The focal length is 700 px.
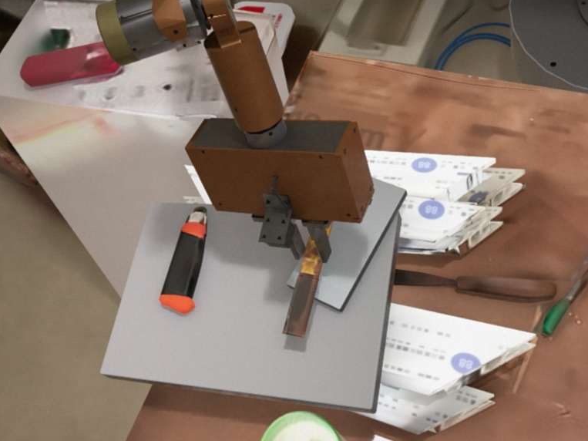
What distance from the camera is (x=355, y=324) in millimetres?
722

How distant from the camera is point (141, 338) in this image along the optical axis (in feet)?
2.599

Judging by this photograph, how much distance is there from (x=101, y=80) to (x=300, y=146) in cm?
59.6

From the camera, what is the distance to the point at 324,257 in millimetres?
706

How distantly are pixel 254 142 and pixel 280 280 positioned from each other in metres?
0.217

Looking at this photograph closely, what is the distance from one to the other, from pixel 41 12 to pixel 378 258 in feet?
2.699

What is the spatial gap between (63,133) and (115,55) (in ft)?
2.276

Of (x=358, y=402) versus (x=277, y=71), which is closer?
(x=358, y=402)

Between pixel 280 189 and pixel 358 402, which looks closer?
pixel 280 189

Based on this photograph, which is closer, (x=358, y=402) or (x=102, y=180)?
(x=358, y=402)

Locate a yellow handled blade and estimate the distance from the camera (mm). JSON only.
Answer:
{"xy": [310, 277], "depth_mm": 715}

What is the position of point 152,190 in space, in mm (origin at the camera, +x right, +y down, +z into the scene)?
(-241, -52, 1182)

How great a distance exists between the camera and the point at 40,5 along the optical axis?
48.48 inches

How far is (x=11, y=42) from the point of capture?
1.216 m

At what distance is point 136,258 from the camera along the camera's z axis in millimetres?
844

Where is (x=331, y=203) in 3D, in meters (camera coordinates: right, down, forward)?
(0.034, -0.015, 0.617)

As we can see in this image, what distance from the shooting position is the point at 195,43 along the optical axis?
0.534 meters

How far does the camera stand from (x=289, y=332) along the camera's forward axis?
0.697m
